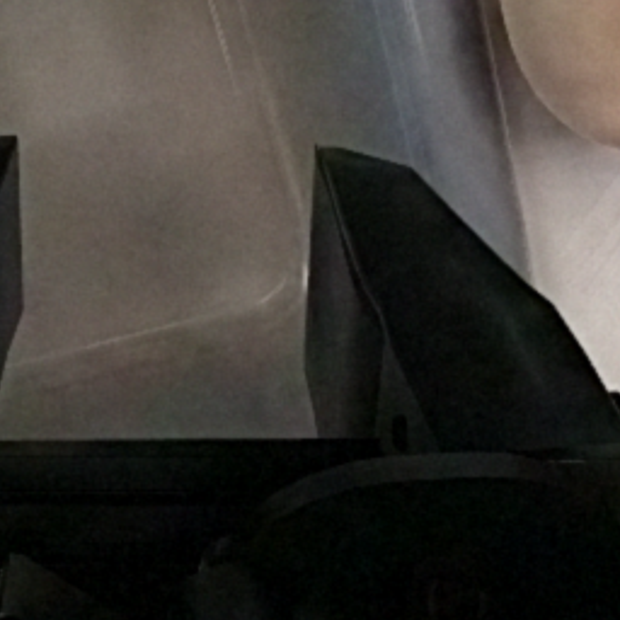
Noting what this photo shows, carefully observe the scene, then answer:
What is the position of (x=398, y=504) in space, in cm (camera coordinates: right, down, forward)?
(0.5, 1.0, 6.4)

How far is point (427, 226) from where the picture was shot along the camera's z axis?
0.10m

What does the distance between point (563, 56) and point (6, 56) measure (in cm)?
12.4

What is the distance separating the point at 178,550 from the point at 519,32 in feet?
0.25

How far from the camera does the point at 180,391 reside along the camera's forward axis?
0.767 ft

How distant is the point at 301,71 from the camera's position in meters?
0.18

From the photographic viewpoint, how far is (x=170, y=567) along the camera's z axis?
0.263 ft

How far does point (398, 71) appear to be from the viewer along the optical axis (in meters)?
0.15

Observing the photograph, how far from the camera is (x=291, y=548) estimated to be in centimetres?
6.5

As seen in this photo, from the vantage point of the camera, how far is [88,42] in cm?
20.6

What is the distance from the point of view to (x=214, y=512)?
0.08m

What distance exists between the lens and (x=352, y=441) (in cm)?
8.4

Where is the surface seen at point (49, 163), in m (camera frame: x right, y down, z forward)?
(-0.054, -0.030, 0.219)

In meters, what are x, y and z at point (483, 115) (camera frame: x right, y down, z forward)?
(0.023, -0.027, 0.149)
